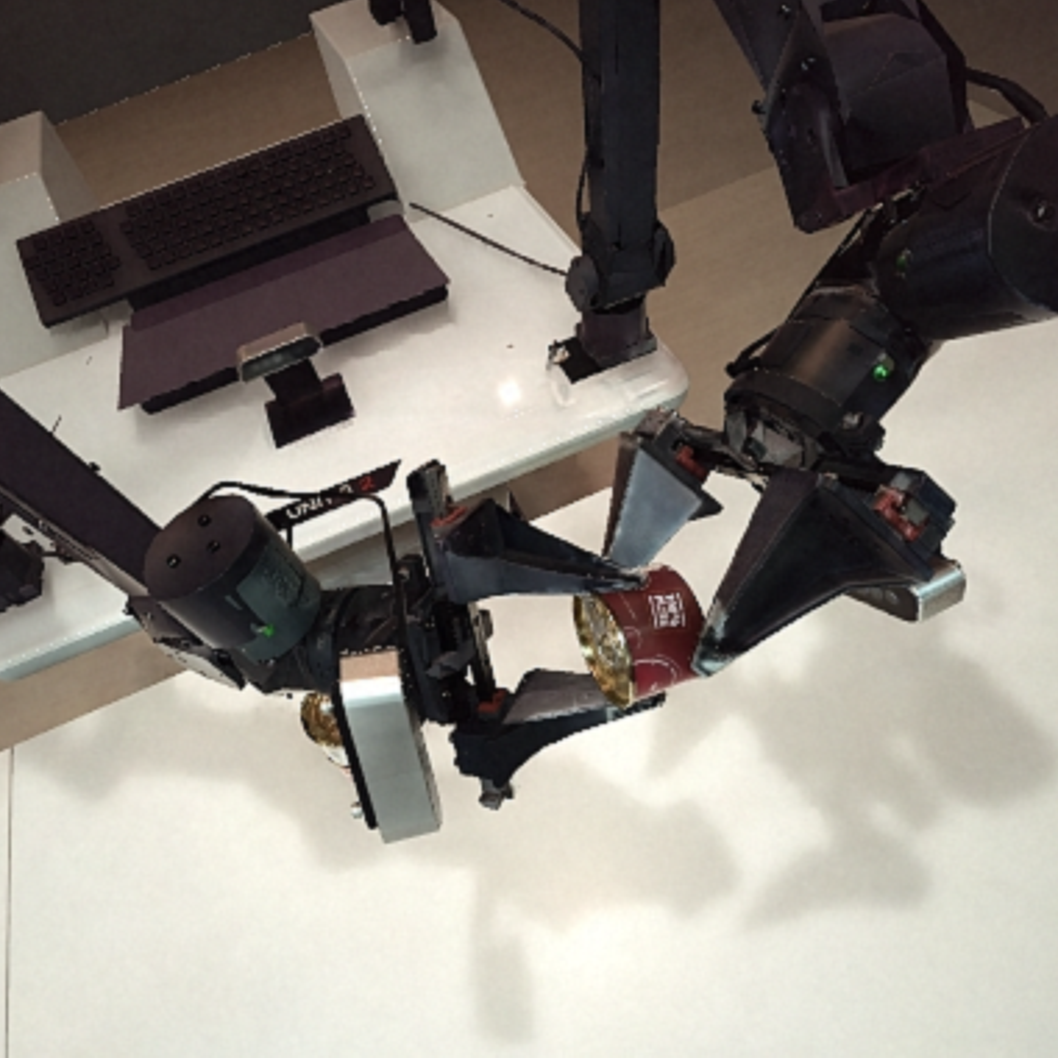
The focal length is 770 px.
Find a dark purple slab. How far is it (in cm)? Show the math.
Position in the image: (288, 290)
Edge pixels: (120, 372), (428, 252)
Size in pixels = sqrt((428 - 120)^2 + (372 - 252)^2) = 331 px
Physical size: about 35.5 cm
Distance from the camera = focal length * physical size / size in pixels = 770 * 35.5 / 331 = 82.6 cm
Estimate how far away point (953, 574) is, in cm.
32.3
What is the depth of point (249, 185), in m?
0.916
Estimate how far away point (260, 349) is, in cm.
66.9
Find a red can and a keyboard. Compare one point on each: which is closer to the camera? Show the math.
Red can: pixel (627, 664), depth: about 30.5 cm
Keyboard: pixel (321, 176), depth: about 92.1 cm
Comparison: 30.5 < 92.1
Answer: red can
